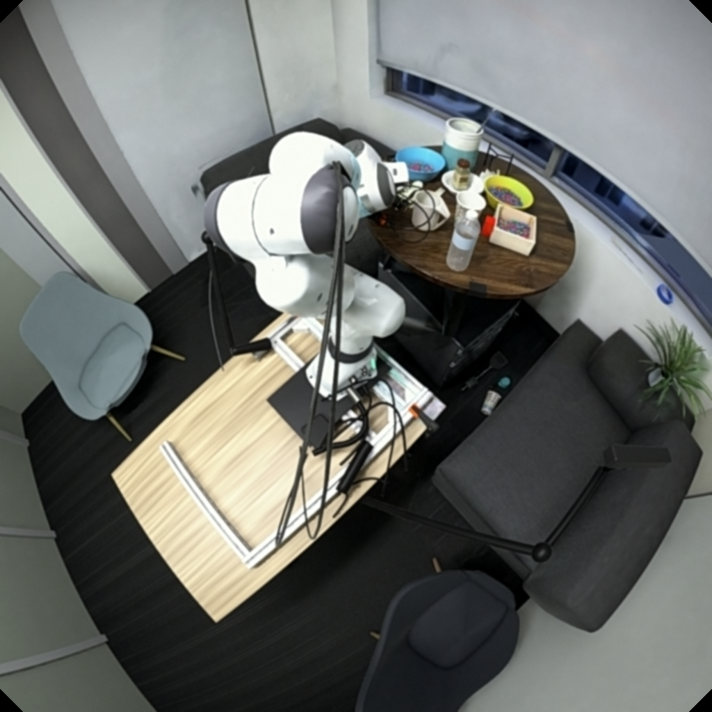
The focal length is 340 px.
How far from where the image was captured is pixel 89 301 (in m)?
1.585

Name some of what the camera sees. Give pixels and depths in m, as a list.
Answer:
- yellow bowl (517, 191): 0.993 m
- blue bowl (405, 156): 1.068 m
- clear plastic water bottle (468, 230): 0.742 m
- gray chair (436, 644): 1.007 m
- pot plant (663, 374): 1.096 m

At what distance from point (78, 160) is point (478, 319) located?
219.6cm

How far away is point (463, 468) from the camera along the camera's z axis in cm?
129.7

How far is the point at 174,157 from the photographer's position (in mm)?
1578

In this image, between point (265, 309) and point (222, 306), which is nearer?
point (222, 306)

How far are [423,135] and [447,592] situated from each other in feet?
7.698

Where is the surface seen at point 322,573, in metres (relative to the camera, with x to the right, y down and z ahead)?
(-0.165, 1.091, 1.433)

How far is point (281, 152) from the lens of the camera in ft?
1.300

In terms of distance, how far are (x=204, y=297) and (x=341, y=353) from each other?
165.8 cm

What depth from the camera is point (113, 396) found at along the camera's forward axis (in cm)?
154.4

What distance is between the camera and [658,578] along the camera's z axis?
63.2 centimetres

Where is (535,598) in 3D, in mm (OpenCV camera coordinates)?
(740, 997, 989)

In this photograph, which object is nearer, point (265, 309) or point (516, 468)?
point (516, 468)

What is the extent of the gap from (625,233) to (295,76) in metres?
2.152

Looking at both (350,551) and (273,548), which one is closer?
(273,548)

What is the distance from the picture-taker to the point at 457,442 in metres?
1.688

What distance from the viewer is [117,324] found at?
1.733m
